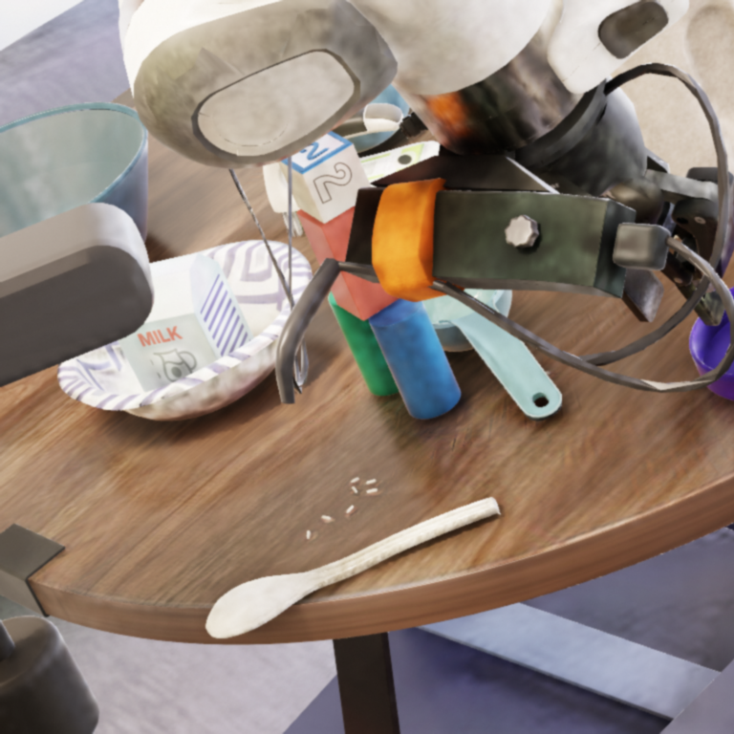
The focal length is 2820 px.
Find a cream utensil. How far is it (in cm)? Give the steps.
Position in the image: (273, 593)
Edge pixels: (205, 626), (469, 503)
Size in pixels = √((469 - 205)² + (626 - 503)²) = 291 px
Physical size ≈ 14.0 cm
Depth = focal length × physical size / size in pixels = 2820 × 14.0 / 291 = 135.7 cm
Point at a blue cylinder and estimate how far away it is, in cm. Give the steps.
Position in the image: (432, 395)
Edge pixels: (391, 302), (440, 414)
Size in pixels = √((440 - 391)² + (414 - 302)²) = 122 px
Physical size ≈ 6.3 cm
Depth = focal length × physical size / size in pixels = 2820 × 6.3 / 122 = 145.6 cm
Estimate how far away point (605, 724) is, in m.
1.894
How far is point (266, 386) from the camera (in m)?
1.535
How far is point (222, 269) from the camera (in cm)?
154.9
